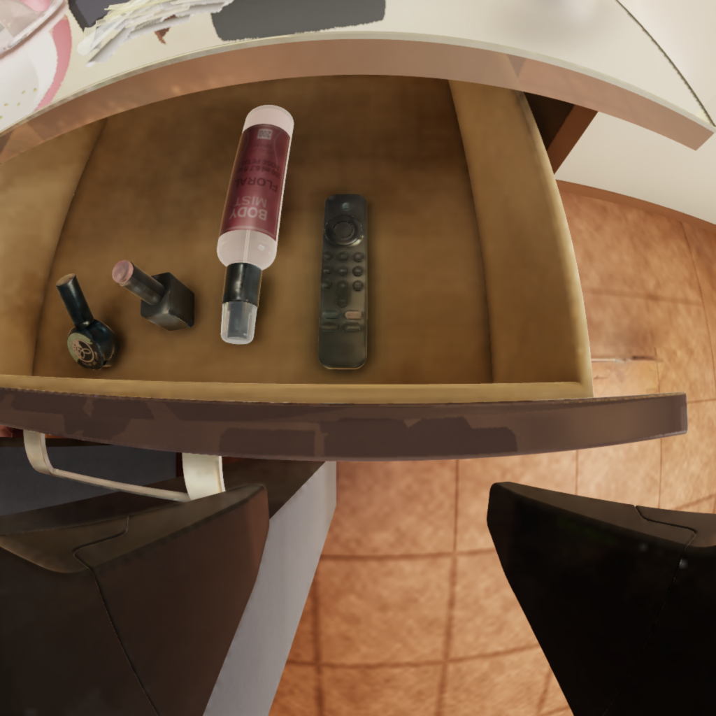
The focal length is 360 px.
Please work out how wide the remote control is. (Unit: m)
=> 0.034 m.
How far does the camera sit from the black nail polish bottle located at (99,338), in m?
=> 0.243 m.
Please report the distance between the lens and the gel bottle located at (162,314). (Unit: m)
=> 0.238 m.
